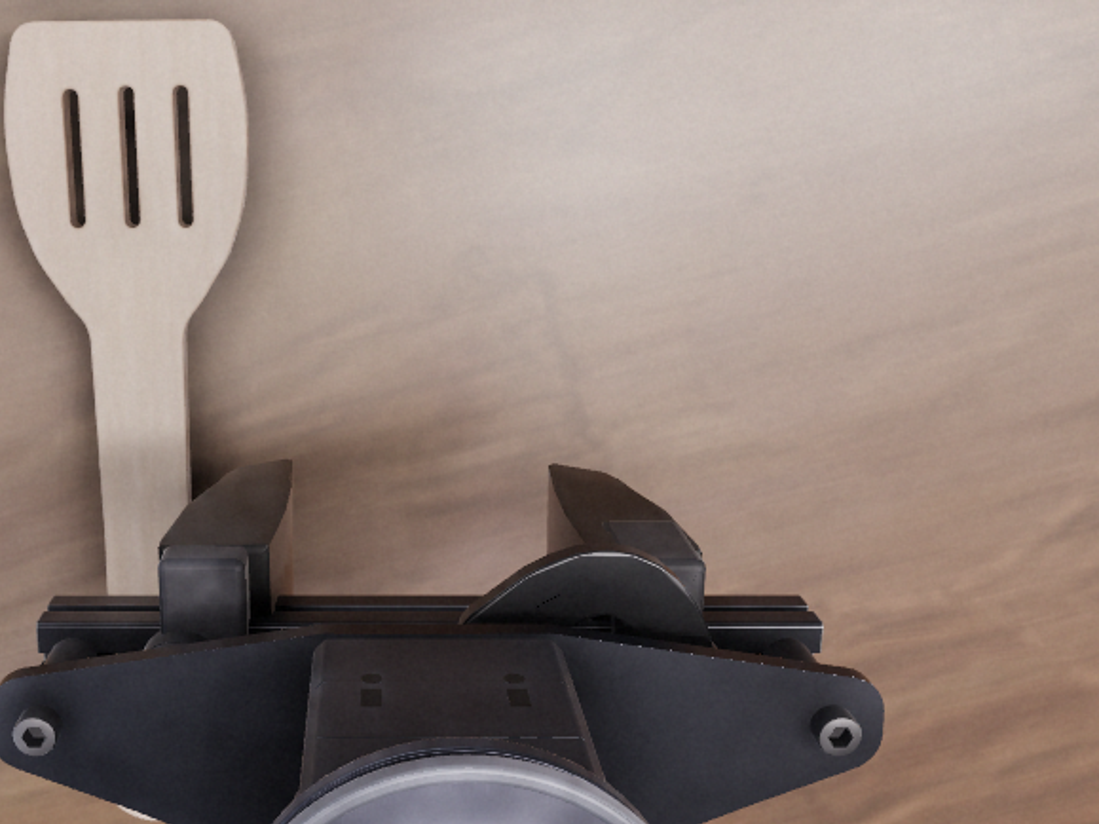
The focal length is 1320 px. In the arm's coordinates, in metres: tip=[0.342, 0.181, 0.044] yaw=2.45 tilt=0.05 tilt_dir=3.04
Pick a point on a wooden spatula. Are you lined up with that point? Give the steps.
Wooden spatula: pixel (137, 445)
Where the gripper would land: (399, 454)
Error right in the picture ≈ -0.049 m
Error up in the picture ≈ 0.005 m
Picture right, in the arm's axes = (cos(yaw), sin(yaw)) = (cos(2.45), sin(2.45)) = (-0.770, 0.638)
Picture up, in the arm's axes = (-sin(yaw), cos(yaw)) = (-0.638, -0.770)
Move = error right × picture right + error up × picture up = -0.049 × (-0.770, 0.638) + 0.005 × (-0.638, -0.770) = (0.035, -0.035) m
Goal = tip + move = (0.342, 0.181) + (0.035, -0.035) = (0.377, 0.146) m
Length of the move = √(0.035² + (-0.035)²) = 0.049 m
Lined up (within 0.02 m)? 0.049 ≥ 0.02, so no
